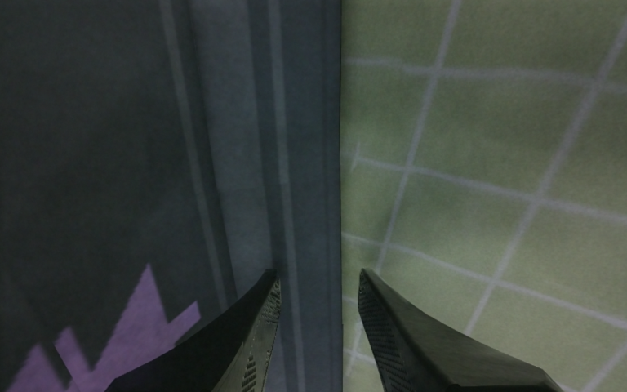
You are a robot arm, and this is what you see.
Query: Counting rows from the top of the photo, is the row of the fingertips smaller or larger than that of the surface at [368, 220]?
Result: Larger
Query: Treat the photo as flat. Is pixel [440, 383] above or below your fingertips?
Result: Below
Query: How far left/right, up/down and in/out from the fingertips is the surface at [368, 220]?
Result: Right: 24mm / up: 28mm / forward: 13mm
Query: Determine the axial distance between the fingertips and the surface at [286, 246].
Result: 9mm
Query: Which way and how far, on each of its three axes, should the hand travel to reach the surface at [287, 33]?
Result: Left: 13mm / up: 106mm / forward: 6mm
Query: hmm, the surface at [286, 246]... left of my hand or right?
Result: Left
